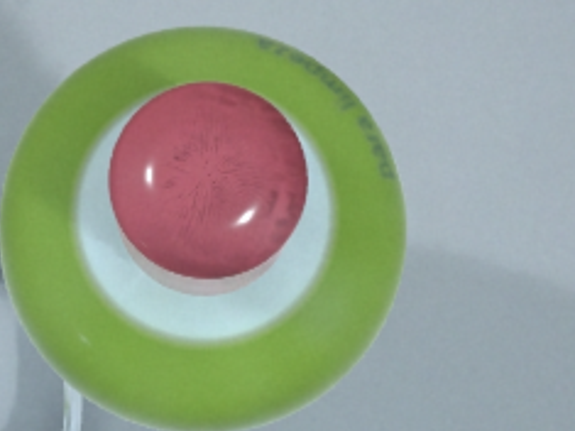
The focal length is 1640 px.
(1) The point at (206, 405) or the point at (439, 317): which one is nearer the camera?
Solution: The point at (206, 405).
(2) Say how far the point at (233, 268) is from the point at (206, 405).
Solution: 0.047m.
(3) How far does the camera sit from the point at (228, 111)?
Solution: 0.218m.
